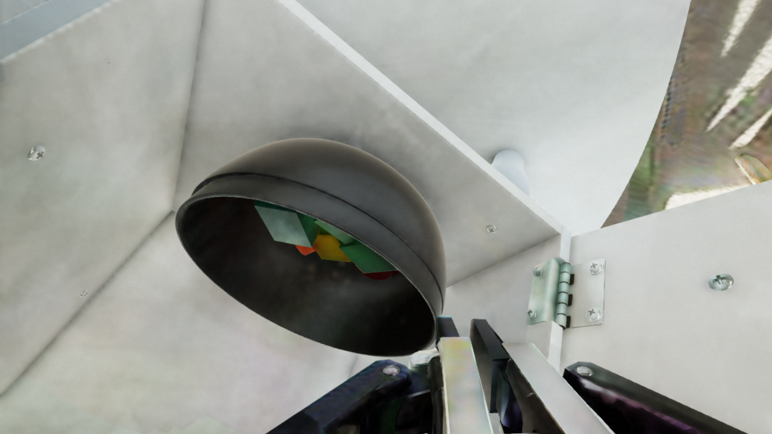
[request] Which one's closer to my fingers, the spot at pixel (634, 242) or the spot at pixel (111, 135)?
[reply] spot at pixel (634, 242)
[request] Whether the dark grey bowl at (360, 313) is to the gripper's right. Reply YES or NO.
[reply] NO
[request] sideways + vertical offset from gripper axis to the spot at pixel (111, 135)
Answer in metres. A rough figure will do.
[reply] 0.17 left, then 0.09 up
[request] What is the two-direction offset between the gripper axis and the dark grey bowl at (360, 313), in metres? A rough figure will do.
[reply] 0.06 left, then 0.04 down
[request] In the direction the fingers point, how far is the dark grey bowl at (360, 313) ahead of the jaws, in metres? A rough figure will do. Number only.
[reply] 0.14
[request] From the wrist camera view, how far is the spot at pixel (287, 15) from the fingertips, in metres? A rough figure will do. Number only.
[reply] 0.18
